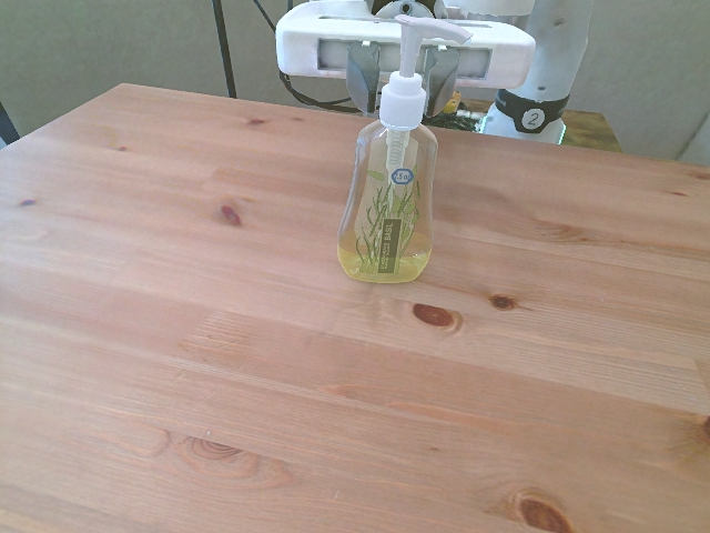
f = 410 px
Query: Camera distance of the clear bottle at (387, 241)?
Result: 0.309m
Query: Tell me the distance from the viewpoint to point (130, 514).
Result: 0.212m
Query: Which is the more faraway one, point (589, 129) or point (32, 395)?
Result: point (589, 129)
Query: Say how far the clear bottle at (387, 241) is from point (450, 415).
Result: 0.128m
